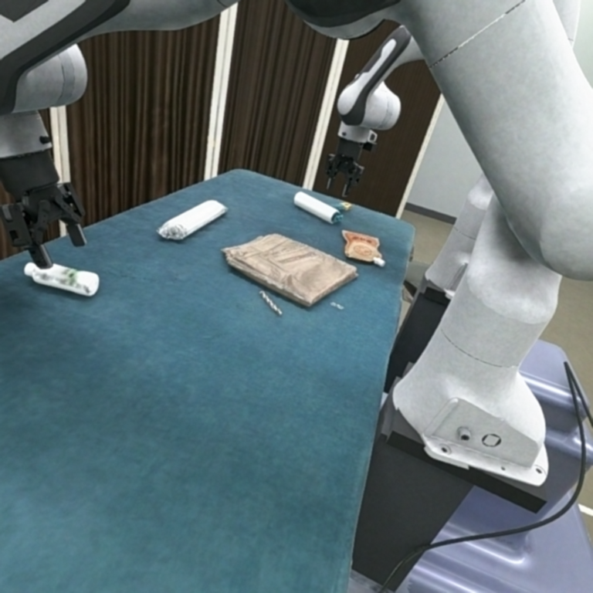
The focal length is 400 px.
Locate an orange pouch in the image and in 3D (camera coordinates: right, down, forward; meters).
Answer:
(356, 249), at (0.160, -0.125, 1.080)

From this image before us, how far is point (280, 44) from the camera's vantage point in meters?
1.606

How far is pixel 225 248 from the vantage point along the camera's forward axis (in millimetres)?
955

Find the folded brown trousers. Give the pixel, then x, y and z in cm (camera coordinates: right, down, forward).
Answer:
[274, 254], at (-5.1, -9.7, 93.1)

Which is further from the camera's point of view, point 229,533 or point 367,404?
point 367,404

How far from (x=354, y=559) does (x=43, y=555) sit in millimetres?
540

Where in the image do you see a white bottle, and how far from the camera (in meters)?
(67, 276), 0.665 meters

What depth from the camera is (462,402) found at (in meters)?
0.512

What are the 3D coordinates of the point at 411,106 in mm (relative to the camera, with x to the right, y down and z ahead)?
(554, -919, 1955)

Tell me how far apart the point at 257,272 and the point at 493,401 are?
50.8 cm

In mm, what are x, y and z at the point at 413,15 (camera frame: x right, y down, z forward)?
(108, -259, 373)

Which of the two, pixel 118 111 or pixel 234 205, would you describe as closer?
pixel 234 205

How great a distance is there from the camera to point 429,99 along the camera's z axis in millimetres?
1948

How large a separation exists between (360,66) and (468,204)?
4.137 ft

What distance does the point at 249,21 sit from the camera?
4.829 feet

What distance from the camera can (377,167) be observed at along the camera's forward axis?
82.70 inches

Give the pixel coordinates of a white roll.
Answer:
(204, 216)

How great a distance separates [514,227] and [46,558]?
21.19 inches

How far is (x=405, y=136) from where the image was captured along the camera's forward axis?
2.029 metres

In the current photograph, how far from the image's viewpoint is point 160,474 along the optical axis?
0.449 metres

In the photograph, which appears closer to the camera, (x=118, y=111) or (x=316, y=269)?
(x=316, y=269)
